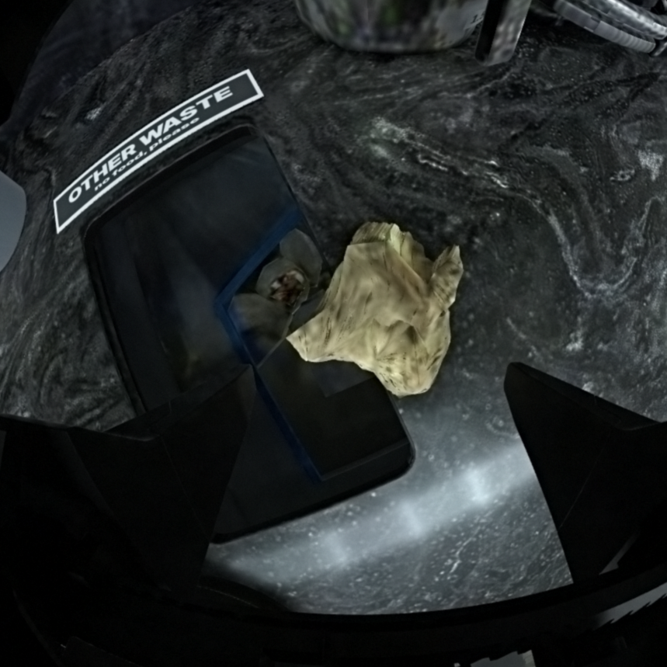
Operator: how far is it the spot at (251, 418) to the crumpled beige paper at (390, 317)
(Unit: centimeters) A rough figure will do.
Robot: approximately 34 centimeters
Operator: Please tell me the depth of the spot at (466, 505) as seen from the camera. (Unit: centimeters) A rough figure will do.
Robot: approximately 17 centimeters
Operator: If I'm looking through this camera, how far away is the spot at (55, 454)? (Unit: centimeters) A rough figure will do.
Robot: approximately 4 centimeters
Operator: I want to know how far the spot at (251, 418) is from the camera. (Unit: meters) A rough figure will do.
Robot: approximately 0.44 meters
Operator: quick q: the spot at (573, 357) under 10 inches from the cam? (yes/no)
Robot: yes
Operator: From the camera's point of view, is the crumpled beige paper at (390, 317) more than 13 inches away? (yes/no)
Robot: no
